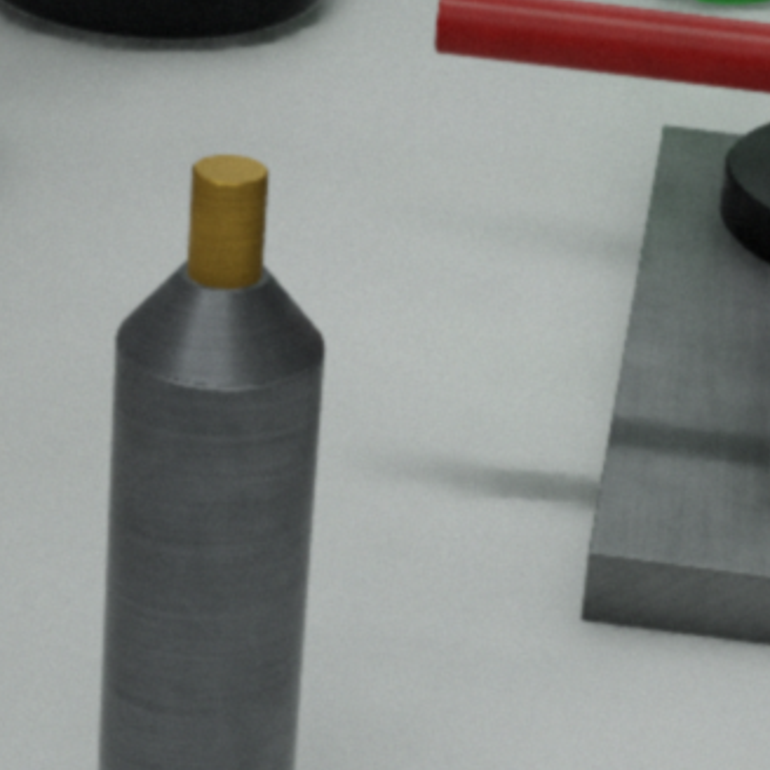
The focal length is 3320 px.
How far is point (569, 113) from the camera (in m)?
0.80
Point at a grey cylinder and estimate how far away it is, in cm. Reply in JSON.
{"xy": [212, 677], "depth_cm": 45.1}
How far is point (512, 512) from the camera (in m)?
0.62
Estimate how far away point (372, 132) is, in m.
0.78
